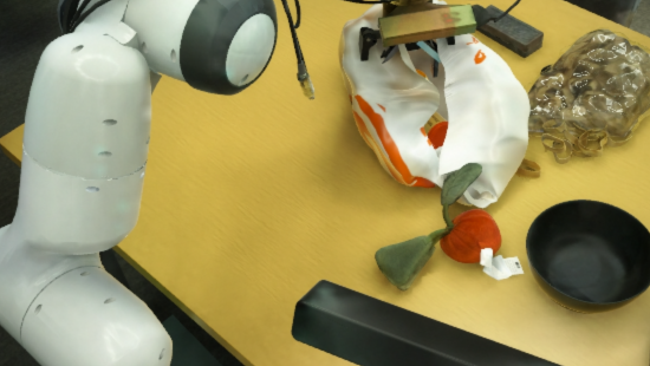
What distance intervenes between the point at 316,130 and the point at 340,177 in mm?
116

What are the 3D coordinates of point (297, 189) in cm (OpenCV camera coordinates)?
(-4.3, 1.0, 126.7)

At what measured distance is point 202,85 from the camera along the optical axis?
716 mm

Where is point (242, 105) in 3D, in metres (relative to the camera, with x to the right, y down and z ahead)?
(-0.142, -0.134, 1.406)

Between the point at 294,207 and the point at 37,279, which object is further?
the point at 294,207

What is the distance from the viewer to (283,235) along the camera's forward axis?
3.967 ft

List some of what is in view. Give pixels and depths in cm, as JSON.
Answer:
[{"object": "black bowl", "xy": [576, 252], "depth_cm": 113.6}]

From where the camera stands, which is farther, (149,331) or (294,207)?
(294,207)

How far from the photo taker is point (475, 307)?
1.10 m

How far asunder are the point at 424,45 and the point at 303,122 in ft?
0.83

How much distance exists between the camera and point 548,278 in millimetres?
1108

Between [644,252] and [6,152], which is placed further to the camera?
[6,152]

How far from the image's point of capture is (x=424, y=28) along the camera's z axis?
3.673ft

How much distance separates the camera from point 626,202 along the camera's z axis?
119.3 centimetres

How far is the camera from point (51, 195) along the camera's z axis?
715 mm

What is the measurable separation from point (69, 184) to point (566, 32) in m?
1.04

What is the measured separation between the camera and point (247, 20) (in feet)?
2.28

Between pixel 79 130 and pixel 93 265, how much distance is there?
203 millimetres
